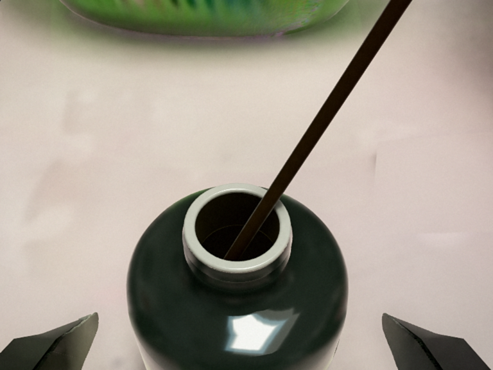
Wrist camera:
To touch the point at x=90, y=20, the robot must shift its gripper 9 cm to the left, 11 cm up and 18 cm forward.
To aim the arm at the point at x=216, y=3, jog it 1 cm to the left and 12 cm up.
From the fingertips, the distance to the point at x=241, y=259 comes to 2 cm.
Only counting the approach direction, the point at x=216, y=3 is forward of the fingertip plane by 14 cm.
